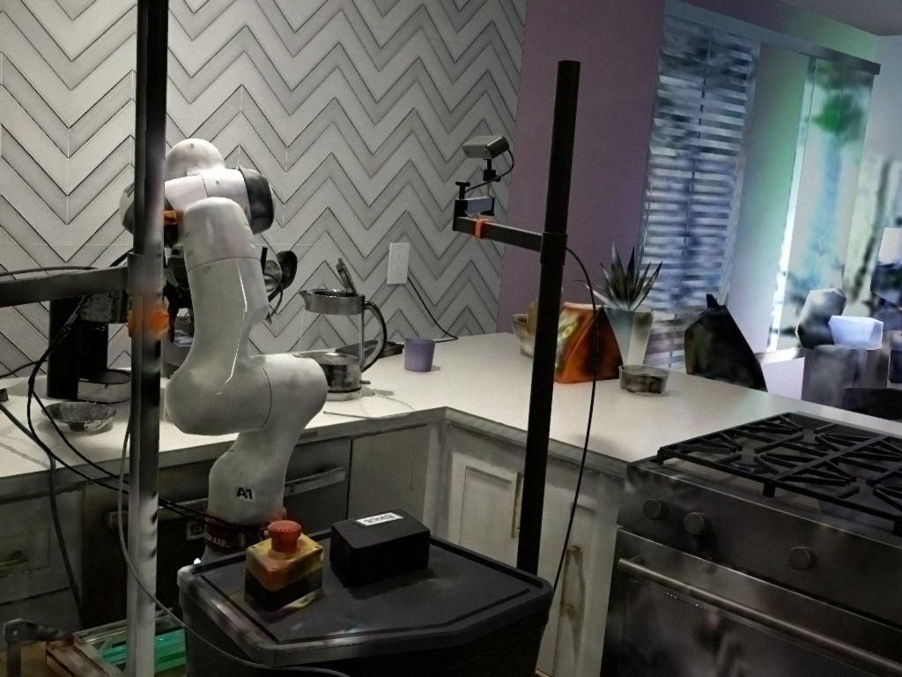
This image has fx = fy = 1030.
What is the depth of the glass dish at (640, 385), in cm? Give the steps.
Actual span ≈ 12.3 cm
Edges: (619, 380), (667, 380)
Span in pixels = 667 - 619 = 48 px
Distance = focal length * actual span / span in pixels = 1030 * 12.3 / 48 = 263.9 cm
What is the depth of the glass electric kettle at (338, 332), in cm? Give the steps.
Actual span ≈ 22.7 cm
Edges: (307, 290), (366, 369)
Span in pixels = sqrt((366 - 307)^2 + (369 - 290)^2) = 99 px
Distance = focal length * actual span / span in pixels = 1030 * 22.7 / 99 = 236.2 cm
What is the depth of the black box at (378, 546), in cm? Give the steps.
Actual span ≈ 13.7 cm
Edges: (329, 559), (430, 534)
Span in pixels = sqrt((430 - 329)^2 + (559 - 534)^2) = 104 px
Distance = focal length * actual span / span in pixels = 1030 * 13.7 / 104 = 135.7 cm
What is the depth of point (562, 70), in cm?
139.5
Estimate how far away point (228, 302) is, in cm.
148.7
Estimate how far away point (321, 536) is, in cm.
147.1
